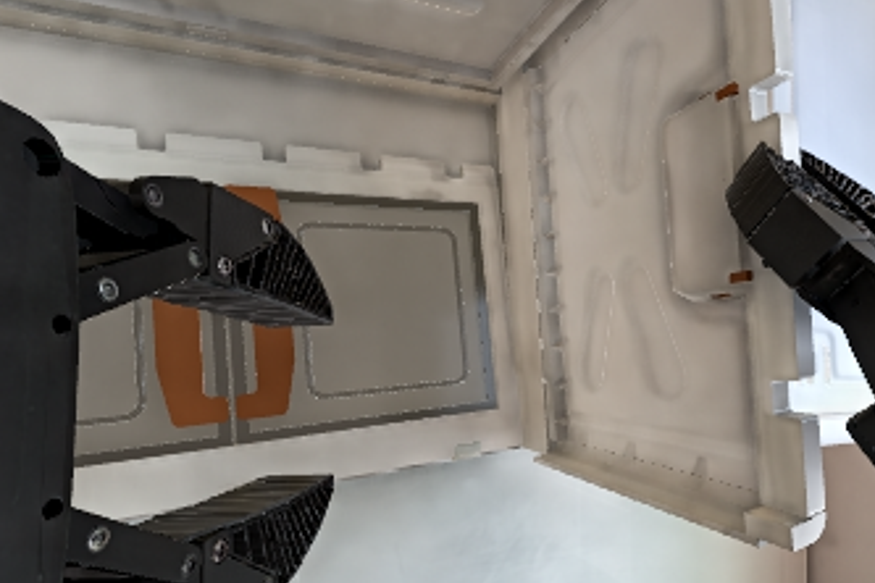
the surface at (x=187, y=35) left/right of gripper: left
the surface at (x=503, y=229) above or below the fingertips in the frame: above
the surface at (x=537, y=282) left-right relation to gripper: right
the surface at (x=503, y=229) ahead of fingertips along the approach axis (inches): 10
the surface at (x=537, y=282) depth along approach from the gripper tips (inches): 9
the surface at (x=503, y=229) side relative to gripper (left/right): right
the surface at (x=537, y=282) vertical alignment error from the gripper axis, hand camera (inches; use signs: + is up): +4
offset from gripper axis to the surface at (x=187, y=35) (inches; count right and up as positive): [-6, +9]
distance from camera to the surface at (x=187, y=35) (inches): 13
